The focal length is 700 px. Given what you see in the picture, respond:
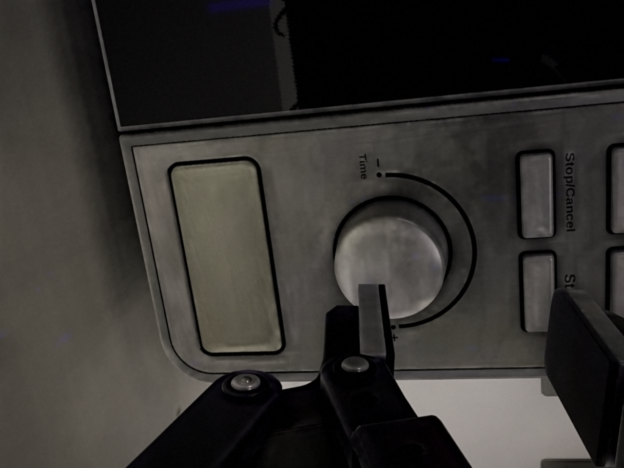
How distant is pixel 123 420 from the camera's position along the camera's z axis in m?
0.221

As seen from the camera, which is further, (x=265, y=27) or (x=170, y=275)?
(x=170, y=275)

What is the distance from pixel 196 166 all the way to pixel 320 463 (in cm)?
10.2

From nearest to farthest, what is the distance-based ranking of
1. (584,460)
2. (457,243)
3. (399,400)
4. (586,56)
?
(399,400)
(586,56)
(457,243)
(584,460)

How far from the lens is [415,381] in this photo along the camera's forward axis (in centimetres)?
55.9

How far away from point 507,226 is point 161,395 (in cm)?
13.7

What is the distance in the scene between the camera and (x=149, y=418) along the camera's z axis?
23.9cm

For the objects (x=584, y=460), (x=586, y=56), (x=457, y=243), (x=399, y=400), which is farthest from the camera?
(x=584, y=460)

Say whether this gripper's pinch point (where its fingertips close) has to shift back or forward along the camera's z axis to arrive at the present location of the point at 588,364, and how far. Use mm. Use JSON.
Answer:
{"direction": "back", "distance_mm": 30}

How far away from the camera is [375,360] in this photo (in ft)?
0.401

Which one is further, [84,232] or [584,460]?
[584,460]

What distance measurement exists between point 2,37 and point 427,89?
4.20 inches

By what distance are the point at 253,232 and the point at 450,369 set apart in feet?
0.226

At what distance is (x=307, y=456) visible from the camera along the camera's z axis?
0.378 ft

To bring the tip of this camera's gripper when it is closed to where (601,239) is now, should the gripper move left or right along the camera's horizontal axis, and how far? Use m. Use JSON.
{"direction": "right", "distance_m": 0.039}

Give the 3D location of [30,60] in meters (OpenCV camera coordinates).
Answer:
(-0.074, -0.046, 0.184)

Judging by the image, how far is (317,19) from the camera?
176 mm

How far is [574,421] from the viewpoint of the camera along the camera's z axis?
0.145m

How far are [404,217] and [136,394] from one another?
0.371 ft

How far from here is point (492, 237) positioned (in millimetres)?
186

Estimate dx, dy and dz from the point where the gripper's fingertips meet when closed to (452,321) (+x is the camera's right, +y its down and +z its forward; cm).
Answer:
(0.3, 0.3, 3.0)

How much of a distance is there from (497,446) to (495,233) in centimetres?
42.9

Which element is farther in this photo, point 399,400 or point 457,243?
point 457,243

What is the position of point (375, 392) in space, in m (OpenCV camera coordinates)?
(0.010, 0.025, 0.113)

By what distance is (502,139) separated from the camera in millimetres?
177

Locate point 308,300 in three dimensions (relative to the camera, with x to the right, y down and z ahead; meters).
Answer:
(-0.001, 0.019, 0.202)

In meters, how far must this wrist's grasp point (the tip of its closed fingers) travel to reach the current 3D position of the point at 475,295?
0.028
